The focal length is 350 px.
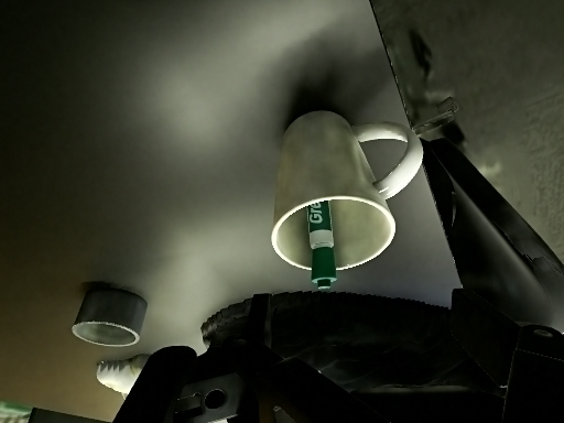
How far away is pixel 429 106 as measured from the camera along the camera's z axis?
1103mm

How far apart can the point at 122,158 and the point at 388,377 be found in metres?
0.581

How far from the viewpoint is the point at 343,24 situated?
235 mm

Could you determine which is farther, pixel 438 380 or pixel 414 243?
pixel 438 380

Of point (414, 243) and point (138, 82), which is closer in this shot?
point (138, 82)

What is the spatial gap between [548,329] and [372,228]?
0.151m

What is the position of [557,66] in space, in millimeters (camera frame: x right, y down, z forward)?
(797, -418, 1014)

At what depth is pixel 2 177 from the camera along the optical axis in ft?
1.105

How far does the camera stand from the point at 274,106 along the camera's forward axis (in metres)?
0.282

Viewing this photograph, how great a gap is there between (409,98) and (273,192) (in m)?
0.889

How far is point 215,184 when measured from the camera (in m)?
0.348

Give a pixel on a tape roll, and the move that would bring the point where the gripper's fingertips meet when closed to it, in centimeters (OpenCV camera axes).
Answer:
[118,322], offset (-25.7, 10.8, 31.3)

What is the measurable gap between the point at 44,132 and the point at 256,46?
0.197 m

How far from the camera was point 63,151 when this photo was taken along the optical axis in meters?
0.314

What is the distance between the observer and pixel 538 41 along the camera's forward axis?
0.957 meters

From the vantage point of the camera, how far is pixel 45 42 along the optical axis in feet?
0.791

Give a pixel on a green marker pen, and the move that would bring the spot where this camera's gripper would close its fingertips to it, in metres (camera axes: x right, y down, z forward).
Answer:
[315,228], offset (-0.009, -0.030, 0.096)

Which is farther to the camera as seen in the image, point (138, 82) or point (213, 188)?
point (213, 188)

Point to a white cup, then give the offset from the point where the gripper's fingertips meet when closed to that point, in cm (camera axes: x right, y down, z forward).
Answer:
(316, 175), offset (-1.3, -6.5, 5.6)

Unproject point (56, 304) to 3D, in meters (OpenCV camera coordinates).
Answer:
(-0.347, 0.144, 0.542)
